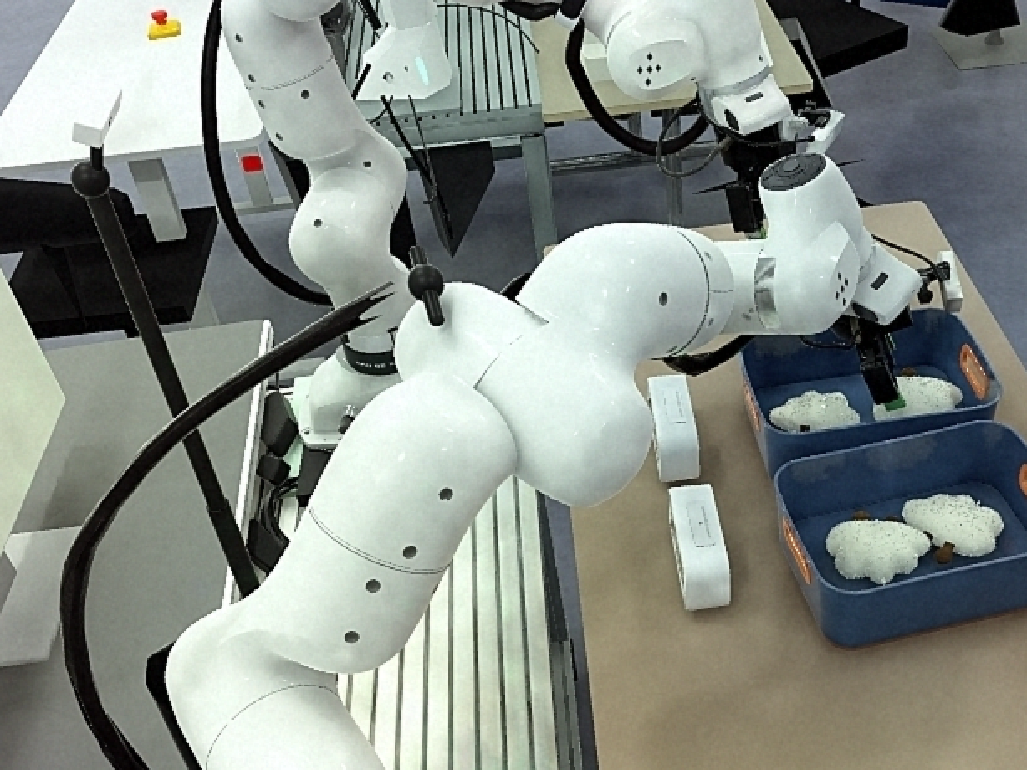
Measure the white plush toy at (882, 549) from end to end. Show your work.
Actual size ≈ 9.8 cm
Opposite edges: (826, 539), (919, 556)
Size in pixels = √((919 − 826)² + (556 − 539)²) = 95 px
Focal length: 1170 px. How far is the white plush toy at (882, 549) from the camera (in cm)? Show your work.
Depth = focal length × actual size ÷ size in pixels = 1170 × 9.8 ÷ 95 = 120.7 cm
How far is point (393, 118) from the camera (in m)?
2.512
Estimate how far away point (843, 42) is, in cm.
311.9
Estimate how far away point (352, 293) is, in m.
1.502
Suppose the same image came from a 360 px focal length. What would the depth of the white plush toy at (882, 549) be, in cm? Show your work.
Depth = focal length × actual size ÷ size in pixels = 360 × 9.8 ÷ 95 = 37.1 cm
